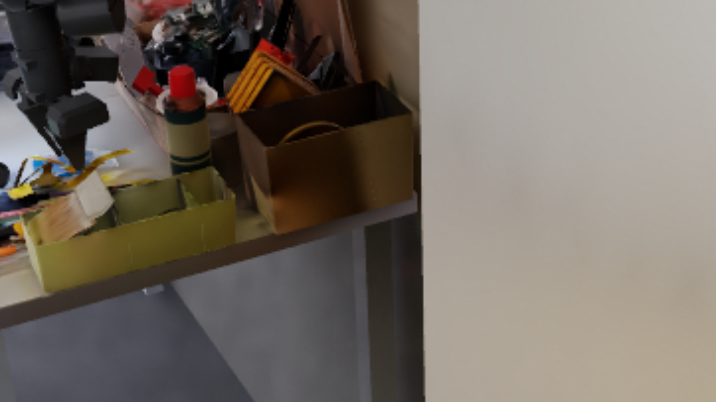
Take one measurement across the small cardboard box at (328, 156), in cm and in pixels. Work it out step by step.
Actual size ≈ 20.1 cm
Edge pixels: (243, 177), (413, 136)
Size in the image = √((413 − 243)² + (177 − 136)²) = 175 px
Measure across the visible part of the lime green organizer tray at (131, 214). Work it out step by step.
Actual size ≈ 23.3 cm
Edge pixels: (29, 254), (234, 203)
Size in the image = √((234 − 29)² + (254 − 203)²) = 211 px
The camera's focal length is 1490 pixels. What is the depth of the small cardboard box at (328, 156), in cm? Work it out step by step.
Depth = focal length × actual size ÷ size in the image = 1490 × 20.1 ÷ 175 = 171.1 cm
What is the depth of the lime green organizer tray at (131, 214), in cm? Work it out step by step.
Depth = focal length × actual size ÷ size in the image = 1490 × 23.3 ÷ 211 = 164.5 cm
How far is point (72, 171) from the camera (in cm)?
179.7
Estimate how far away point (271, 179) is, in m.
1.650
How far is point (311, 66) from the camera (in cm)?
191.9
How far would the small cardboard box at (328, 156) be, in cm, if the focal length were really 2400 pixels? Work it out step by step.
Depth = focal length × actual size ÷ size in the image = 2400 × 20.1 ÷ 175 = 275.7 cm
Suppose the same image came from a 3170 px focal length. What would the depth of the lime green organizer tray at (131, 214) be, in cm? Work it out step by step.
Depth = focal length × actual size ÷ size in the image = 3170 × 23.3 ÷ 211 = 350.1 cm
